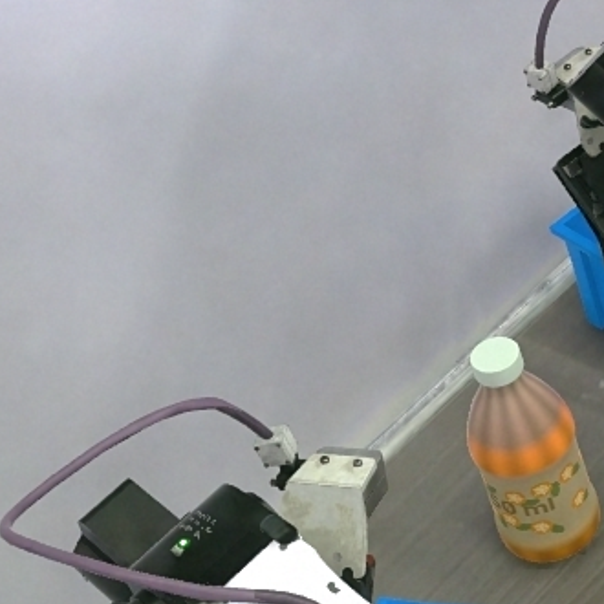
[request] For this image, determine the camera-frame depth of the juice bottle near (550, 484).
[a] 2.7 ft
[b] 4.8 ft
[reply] b
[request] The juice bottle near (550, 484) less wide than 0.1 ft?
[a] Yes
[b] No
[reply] b
